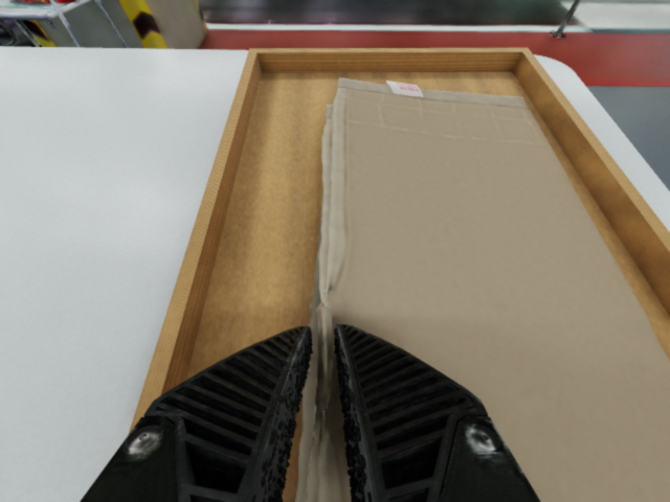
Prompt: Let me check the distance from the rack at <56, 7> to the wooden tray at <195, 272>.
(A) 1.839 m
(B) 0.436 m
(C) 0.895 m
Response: (A) 1.839 m

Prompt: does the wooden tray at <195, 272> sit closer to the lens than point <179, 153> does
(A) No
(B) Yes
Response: (B) Yes

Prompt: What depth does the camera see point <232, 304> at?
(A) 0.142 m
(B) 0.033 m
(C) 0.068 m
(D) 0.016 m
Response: (A) 0.142 m

